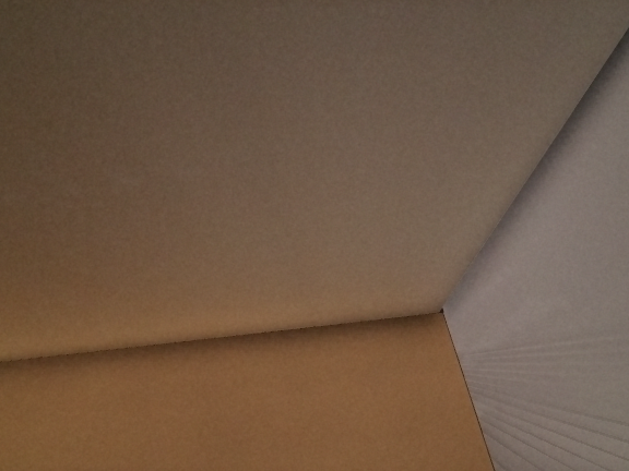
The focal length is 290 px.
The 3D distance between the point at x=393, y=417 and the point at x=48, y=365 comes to 99 millimetres.
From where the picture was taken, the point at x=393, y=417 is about 69 millimetres away.
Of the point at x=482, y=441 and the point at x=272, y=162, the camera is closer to the point at x=272, y=162.
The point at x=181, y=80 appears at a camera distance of 25 millimetres.
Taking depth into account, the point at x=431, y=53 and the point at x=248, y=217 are 28 millimetres apart.
